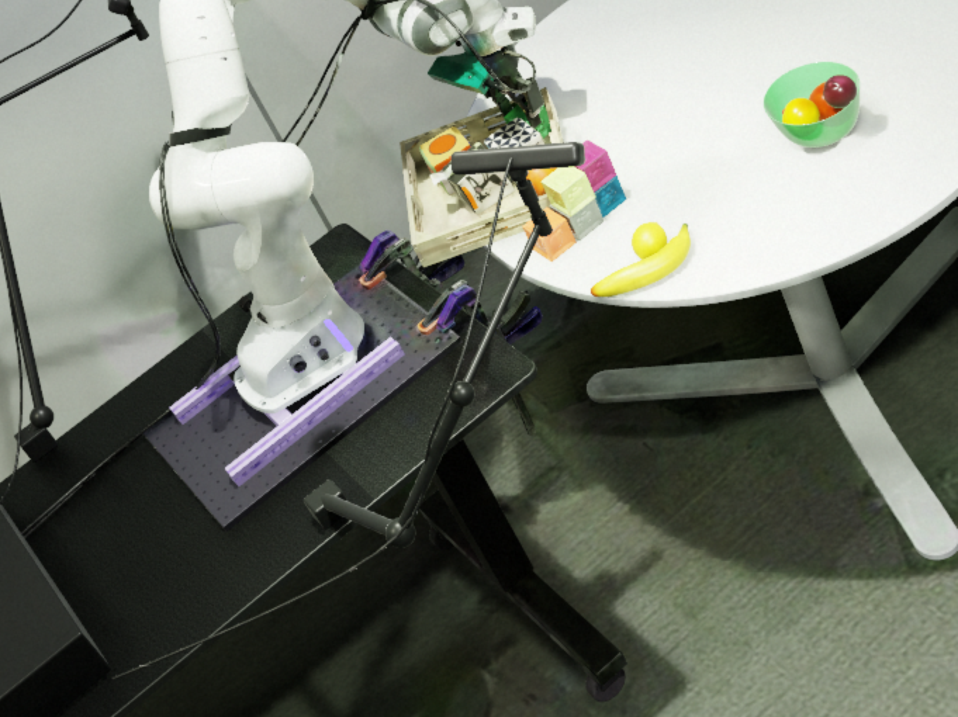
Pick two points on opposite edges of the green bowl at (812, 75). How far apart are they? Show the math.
Real span ≈ 15.1 cm
Opposite edges: (763, 104), (859, 104)
Span in pixels = 859 − 763 = 96 px
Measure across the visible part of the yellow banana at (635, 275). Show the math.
Real span ≈ 15.6 cm
Opposite edges: (606, 296), (690, 239)
Span in pixels = √((690 − 606)² + (296 − 239)²) = 102 px
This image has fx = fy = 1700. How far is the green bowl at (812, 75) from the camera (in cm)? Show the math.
Depth = focal length × real span / span in pixels = 1700 × 15.1 / 96 = 267.4 cm
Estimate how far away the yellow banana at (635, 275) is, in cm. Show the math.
Depth = focal length × real span / span in pixels = 1700 × 15.6 / 102 = 260.0 cm
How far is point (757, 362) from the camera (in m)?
3.38
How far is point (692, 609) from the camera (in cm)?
303.4
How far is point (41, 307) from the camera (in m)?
3.48
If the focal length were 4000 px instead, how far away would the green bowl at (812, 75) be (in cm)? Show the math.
Depth = focal length × real span / span in pixels = 4000 × 15.1 / 96 = 629.2 cm
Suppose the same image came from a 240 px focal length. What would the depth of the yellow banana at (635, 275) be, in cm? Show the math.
Depth = focal length × real span / span in pixels = 240 × 15.6 / 102 = 36.7 cm
